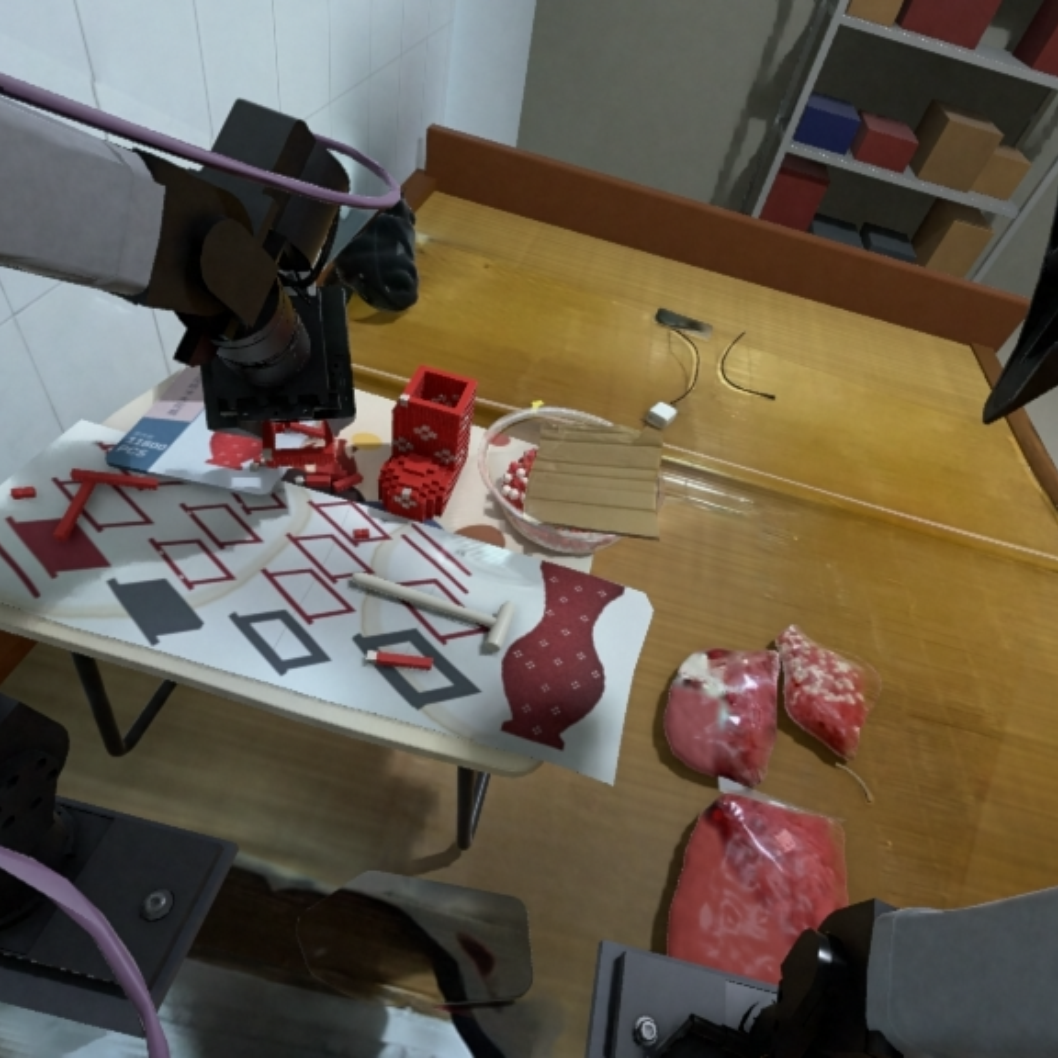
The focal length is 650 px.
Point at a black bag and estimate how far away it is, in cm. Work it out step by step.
Location: (371, 252)
Edge pixels: (361, 233), (418, 292)
Span in pixels = √((418 − 361)² + (292 − 233)²) = 82 px
True span ≈ 17.0 cm
Distance = focal length × true span / span in pixels = 650 × 17.0 / 82 = 134.8 cm
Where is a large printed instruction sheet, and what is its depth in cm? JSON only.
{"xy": [259, 601], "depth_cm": 51.9}
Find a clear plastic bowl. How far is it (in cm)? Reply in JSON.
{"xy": [572, 542], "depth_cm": 58.7}
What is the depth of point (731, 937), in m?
0.680
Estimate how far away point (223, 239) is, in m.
0.293
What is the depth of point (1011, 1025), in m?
0.218
